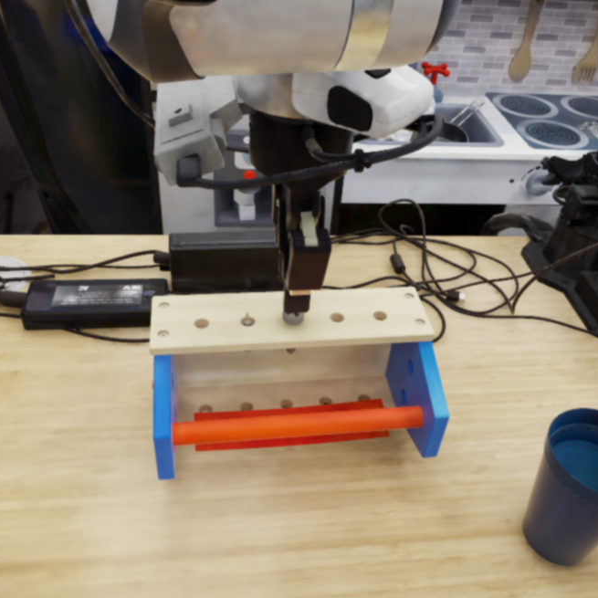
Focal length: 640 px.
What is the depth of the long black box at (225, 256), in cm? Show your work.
Physical size ≈ 7.1 cm
Opposite edges: (225, 231), (226, 290)
Size in pixels = sqrt((226 - 225)^2 + (290 - 231)^2) = 59 px
Distance = focal length * physical size / size in pixels = 640 * 7.1 / 59 = 77.0 cm
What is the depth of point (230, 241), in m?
0.76
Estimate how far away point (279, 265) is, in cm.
56.0
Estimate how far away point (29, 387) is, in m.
0.65
